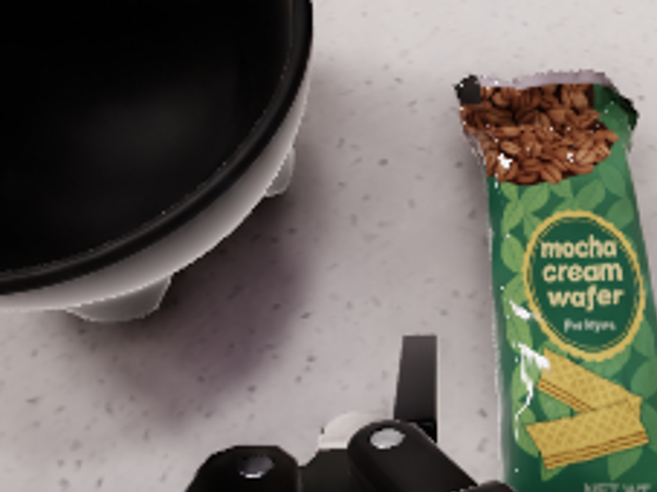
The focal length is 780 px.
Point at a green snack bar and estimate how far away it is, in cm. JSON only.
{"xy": [603, 473], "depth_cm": 16.1}
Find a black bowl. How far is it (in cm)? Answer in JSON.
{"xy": [140, 94], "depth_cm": 23.2}
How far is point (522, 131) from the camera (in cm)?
20.8
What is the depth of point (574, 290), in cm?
18.1
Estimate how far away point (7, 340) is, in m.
0.20
